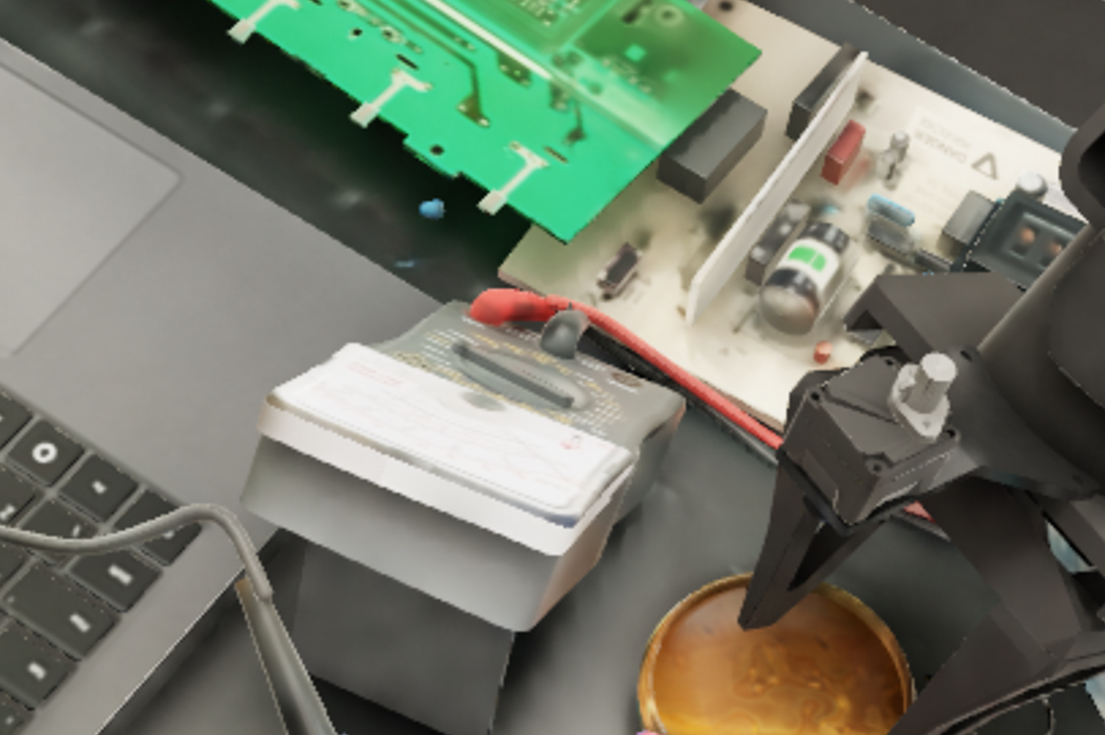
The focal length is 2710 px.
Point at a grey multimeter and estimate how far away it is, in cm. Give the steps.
Position in the image: (507, 445)
Endpoints: (281, 386), (580, 579)
Size in the image = √((580 - 281)² + (579 - 386)²) = 356 px
Actual size ≈ 8.8 cm
Depth = focal length × actual size / size in the image = 2710 × 8.8 / 356 = 67.0 cm
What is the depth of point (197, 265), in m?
0.789
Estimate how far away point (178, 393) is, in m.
0.768
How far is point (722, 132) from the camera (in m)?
0.806
